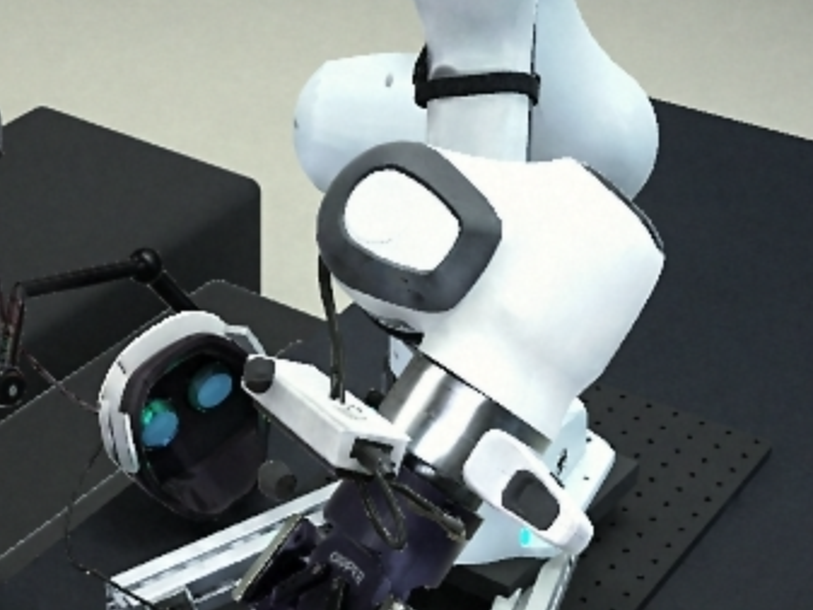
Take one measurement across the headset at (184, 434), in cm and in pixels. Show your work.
Physical size ≈ 17.0 cm
Edges: (184, 311), (184, 515)
Apparent size = 515 - 311 = 204 px
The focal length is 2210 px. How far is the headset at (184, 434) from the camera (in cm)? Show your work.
Depth = focal length * physical size / apparent size = 2210 * 17.0 / 204 = 184.2 cm
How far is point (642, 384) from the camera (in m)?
2.018
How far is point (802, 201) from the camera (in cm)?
230.0
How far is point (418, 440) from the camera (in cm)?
114.6
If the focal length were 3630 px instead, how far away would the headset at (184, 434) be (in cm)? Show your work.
Depth = focal length * physical size / apparent size = 3630 * 17.0 / 204 = 302.5 cm
